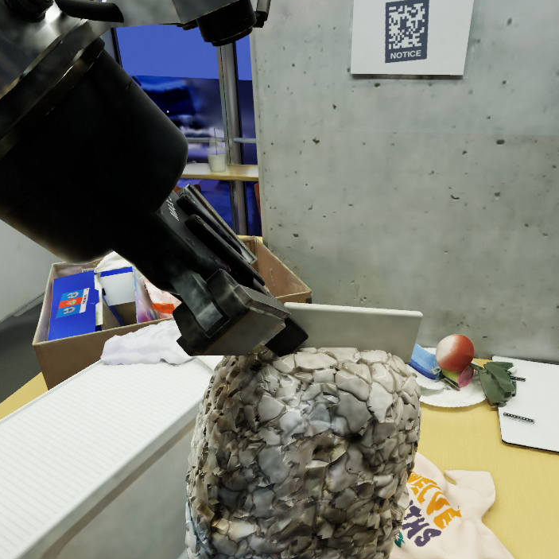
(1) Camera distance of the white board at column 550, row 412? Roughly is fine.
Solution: 0.87 m
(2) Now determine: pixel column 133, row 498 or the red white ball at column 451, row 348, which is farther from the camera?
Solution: the red white ball at column 451, row 348
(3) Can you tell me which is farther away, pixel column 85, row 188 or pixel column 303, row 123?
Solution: pixel column 303, row 123
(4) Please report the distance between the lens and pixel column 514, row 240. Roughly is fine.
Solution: 0.94 m
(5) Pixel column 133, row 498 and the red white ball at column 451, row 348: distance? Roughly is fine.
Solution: 0.69 m
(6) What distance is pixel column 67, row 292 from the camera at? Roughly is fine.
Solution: 0.91 m
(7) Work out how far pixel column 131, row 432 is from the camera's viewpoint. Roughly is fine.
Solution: 0.51 m
